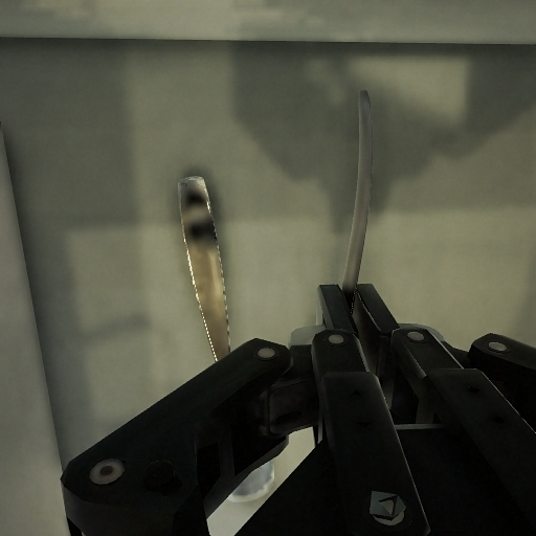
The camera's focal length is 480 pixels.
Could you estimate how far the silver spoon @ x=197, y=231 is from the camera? 186 mm
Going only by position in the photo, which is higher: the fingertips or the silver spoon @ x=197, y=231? the silver spoon @ x=197, y=231
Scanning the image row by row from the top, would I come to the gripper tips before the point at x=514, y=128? no
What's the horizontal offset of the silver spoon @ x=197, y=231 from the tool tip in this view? left by 53 mm
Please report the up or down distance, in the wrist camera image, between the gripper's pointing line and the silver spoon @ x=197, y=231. up by 21 mm
